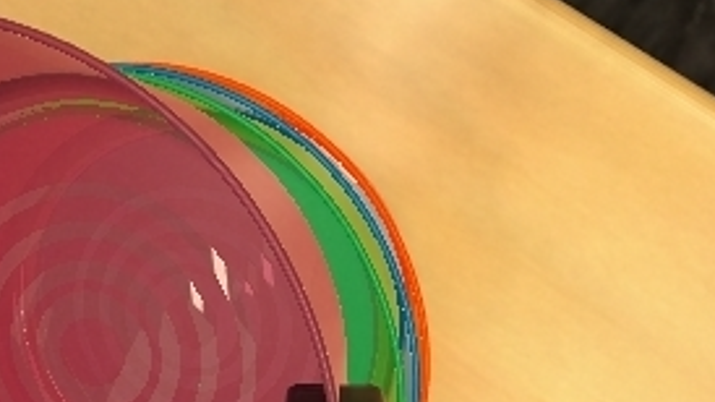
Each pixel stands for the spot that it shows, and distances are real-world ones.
Q1. Please estimate how far the point at (330,53) lies from the point at (562,147).
A1. They're about 5.8 cm apart.

Q2. I'd like the distance from the camera to the point at (562,147).
A2. Its depth is about 24.5 cm.

Q3. distance camera the point at (358,126)
A3. Roughly 25.4 cm from the viewpoint.

